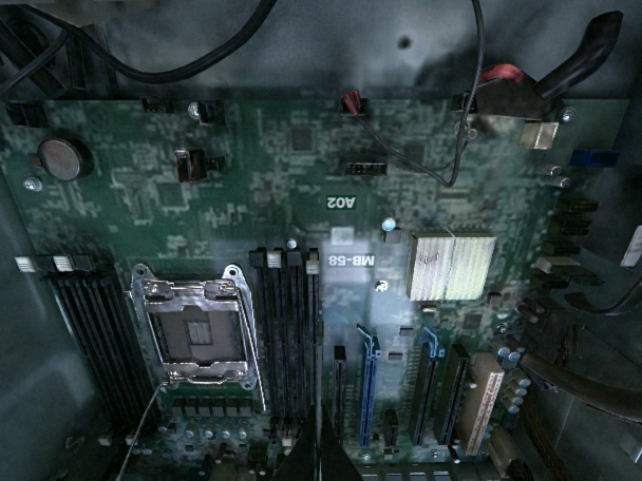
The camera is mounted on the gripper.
- What distance is the surface at column 341, row 209 from the camera at? Tell me briefly.
- Maybe 15 cm.
- farther from camera: the surface at column 153, row 162 than the surface at column 461, row 366? Answer yes or no.
- no
- What's the z-distance of the surface at column 493, row 150 from the camera? Answer in a sentence.
- The depth is 14 cm.
- Given 30 cm, is the surface at column 279, row 29 nearer the camera than that? Answer yes or no.
- yes
- how far the surface at column 461, row 366 from the surface at column 279, row 29
Answer in a sentence.
- It comes to 23 cm.
